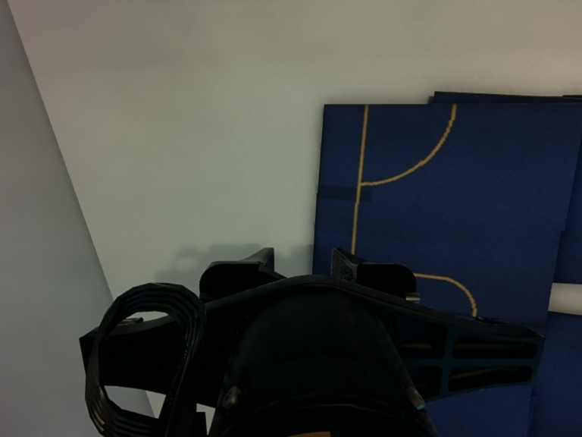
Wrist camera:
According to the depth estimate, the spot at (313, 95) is twenty-three centimetres from the camera.
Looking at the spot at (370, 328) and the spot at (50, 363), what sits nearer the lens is the spot at (370, 328).
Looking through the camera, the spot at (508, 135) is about nineteen centimetres away.
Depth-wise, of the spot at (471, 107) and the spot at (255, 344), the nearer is the spot at (255, 344).
